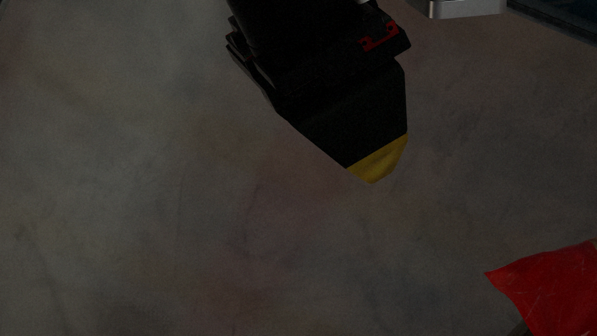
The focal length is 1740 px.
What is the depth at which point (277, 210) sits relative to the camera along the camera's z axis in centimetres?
124.1

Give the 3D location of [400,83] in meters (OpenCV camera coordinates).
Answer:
(0.049, -0.041, 0.842)

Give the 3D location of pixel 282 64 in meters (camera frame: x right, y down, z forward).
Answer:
(-0.007, -0.048, 0.807)

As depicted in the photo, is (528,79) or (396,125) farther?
(528,79)

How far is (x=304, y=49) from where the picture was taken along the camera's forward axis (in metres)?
0.819

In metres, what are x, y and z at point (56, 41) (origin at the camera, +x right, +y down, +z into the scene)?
(-0.175, -0.091, 1.259)

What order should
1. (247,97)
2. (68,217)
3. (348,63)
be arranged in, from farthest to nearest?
(247,97) → (68,217) → (348,63)

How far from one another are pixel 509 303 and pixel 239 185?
0.694 ft

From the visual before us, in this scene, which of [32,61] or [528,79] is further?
[528,79]

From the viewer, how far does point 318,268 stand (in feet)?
4.029

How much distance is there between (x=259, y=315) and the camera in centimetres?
120.1

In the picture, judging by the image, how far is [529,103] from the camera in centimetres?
133.7

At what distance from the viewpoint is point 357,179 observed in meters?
1.269

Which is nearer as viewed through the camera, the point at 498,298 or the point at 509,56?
the point at 498,298

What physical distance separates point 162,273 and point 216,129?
12.2cm

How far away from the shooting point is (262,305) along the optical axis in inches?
47.41

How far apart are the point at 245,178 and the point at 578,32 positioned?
0.362 metres

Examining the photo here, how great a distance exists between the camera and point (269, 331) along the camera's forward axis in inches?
47.12

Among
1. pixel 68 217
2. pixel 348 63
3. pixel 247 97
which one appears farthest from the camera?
pixel 247 97

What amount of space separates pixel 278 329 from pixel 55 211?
0.174m

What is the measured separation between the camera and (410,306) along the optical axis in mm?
1232

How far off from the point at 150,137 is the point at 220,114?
57mm
